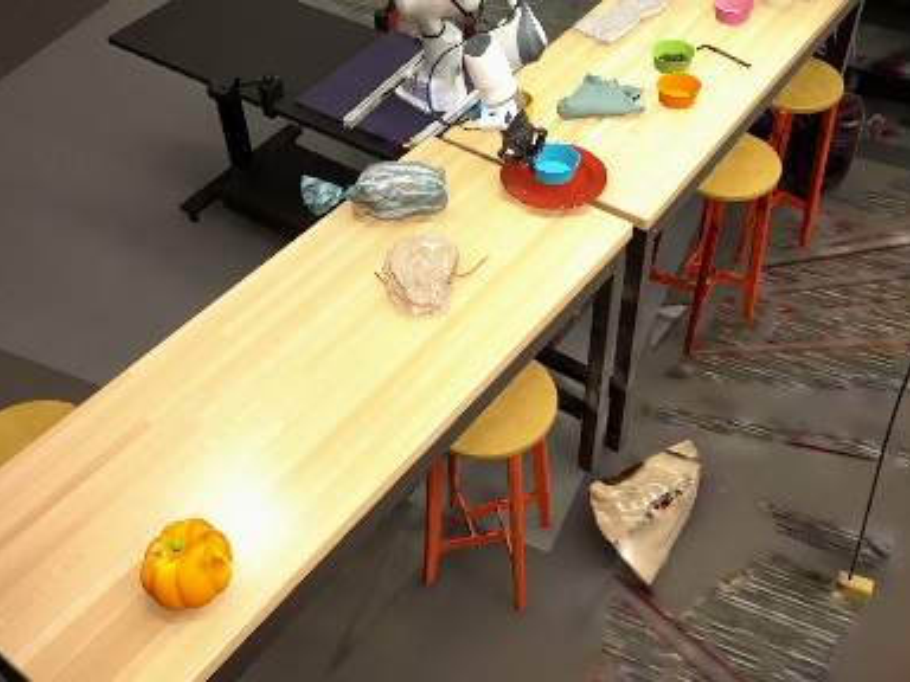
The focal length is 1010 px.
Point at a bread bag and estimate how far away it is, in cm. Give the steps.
Location: (423, 183)
Edge pixels: (305, 202), (444, 183)
Apparent size = √((444 - 305)² + (202 - 183)²) = 140 px
Actual size ≈ 32.9 cm
Distance = focal length · actual size / apparent size = 1010 · 32.9 / 140 = 237.3 cm
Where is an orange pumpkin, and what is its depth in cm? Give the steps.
Location: (171, 578)
Edge pixels: (156, 535), (215, 594)
Apparent size = √((215 - 156)² + (594 - 535)²) = 83 px
Actual size ≈ 13.6 cm
Distance = focal length · actual size / apparent size = 1010 · 13.6 / 83 = 165.5 cm
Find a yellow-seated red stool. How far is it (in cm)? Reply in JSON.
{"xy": [816, 98], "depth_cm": 321.8}
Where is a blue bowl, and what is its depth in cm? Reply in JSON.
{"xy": [553, 162], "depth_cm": 245.7}
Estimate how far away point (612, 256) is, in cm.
234.5
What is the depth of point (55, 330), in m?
3.429
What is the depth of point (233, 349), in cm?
208.1
